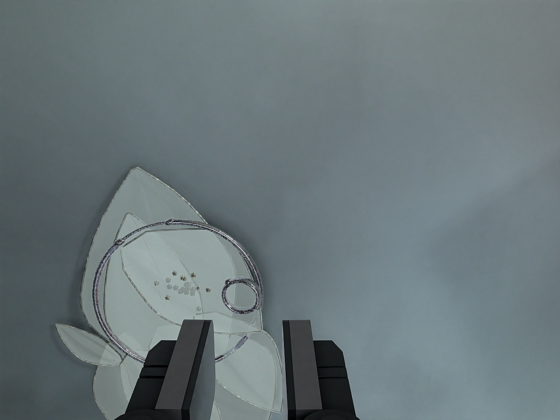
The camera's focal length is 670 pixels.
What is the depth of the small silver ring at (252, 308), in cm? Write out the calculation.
True size ≈ 1.2 cm
Opposite edges: (221, 295), (261, 295)
Apparent size = 261 - 221 = 40 px
Depth = focal length · true size / apparent size = 670 · 1.2 / 40 = 20.1 cm
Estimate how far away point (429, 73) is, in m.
0.18
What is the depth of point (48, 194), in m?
0.20
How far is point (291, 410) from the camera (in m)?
0.13
